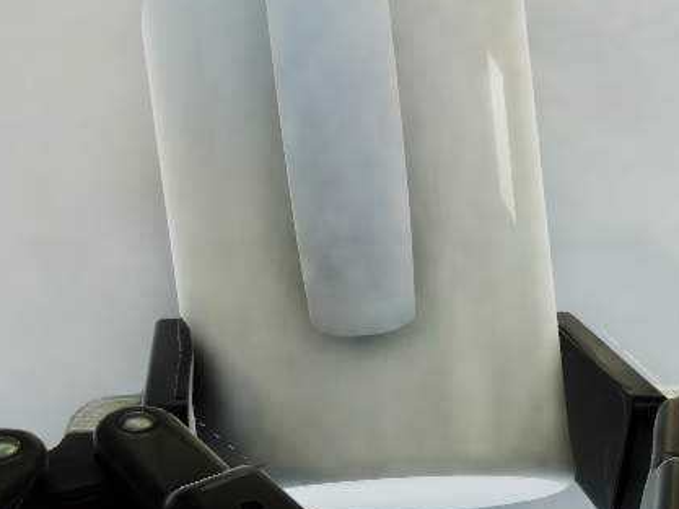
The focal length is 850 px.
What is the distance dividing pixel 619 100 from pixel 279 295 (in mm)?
147

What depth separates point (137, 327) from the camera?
19.5 cm

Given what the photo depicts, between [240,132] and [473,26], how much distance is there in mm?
45

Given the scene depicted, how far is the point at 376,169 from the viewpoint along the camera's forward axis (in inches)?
4.40

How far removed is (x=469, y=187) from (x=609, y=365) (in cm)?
3.7

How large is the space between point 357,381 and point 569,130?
13.5 cm

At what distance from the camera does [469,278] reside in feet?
0.449

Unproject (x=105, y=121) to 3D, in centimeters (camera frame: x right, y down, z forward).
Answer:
(-6.3, -3.6, 22.1)

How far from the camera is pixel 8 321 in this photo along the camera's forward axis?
19.1 cm

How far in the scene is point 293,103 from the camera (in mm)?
110

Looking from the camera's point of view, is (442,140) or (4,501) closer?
(4,501)

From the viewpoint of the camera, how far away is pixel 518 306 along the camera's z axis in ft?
0.463

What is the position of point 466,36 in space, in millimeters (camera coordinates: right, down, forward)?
(21, -38, 152)

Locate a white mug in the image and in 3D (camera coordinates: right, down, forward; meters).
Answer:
(372,252), at (0.004, 0.000, 0.117)

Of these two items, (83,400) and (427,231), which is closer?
(427,231)

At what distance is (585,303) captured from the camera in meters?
0.215

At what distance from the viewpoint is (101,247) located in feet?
0.668
